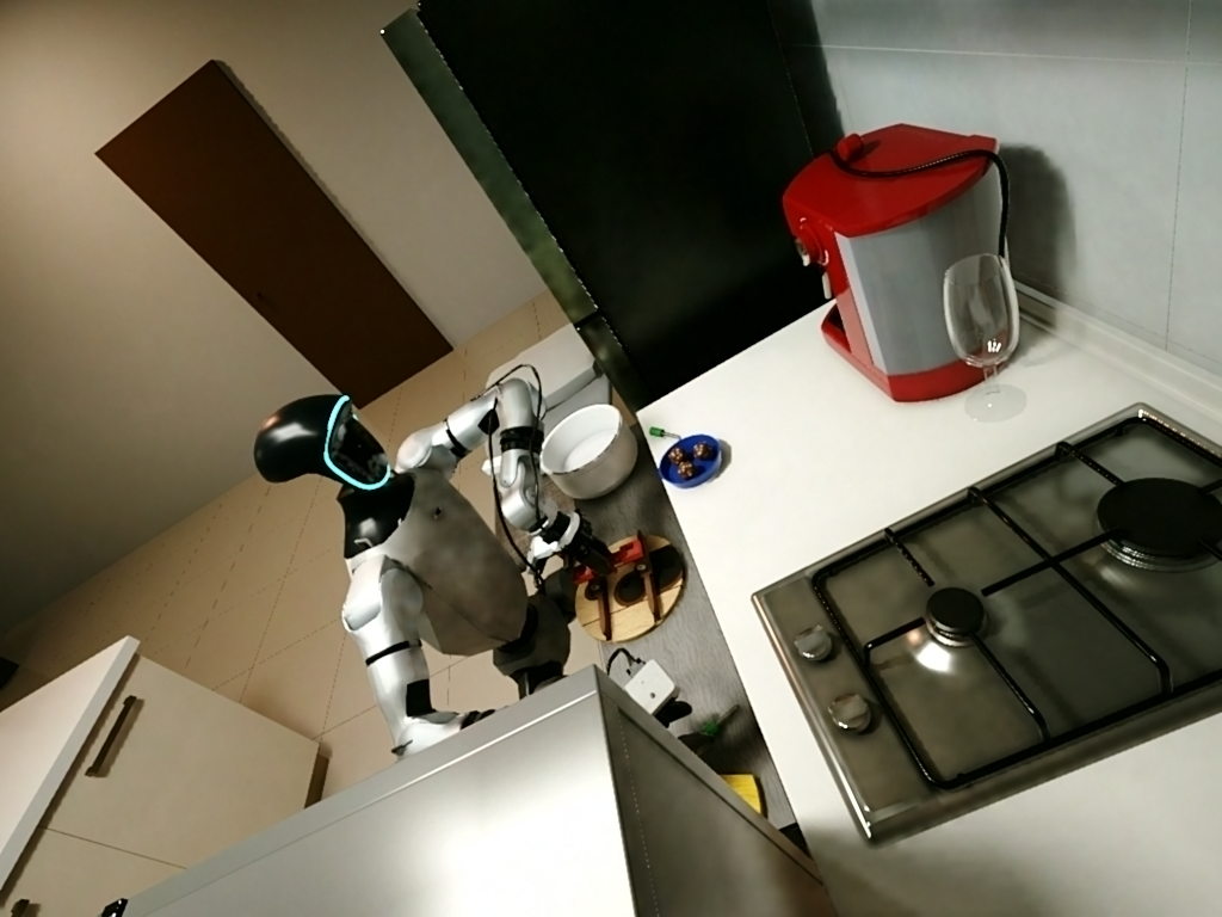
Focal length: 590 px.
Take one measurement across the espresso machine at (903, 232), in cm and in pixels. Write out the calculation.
Physical span ≈ 36.6 cm
Edge pixels: (883, 127), (935, 399)
Span in pixels = √((935 - 883)² + (399 - 127)²) = 277 px
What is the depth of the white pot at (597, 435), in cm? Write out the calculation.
Physical span ≈ 18.3 cm
Edge pixels: (556, 484), (624, 421)
Span in pixels = √((624 - 556)² + (484 - 421)²) = 93 px
Distance = focal length · physical span / span in pixels = 590 · 18.3 / 93 = 116.1 cm
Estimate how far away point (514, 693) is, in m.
1.925
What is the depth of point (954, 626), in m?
0.567
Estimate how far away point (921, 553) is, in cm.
66.8
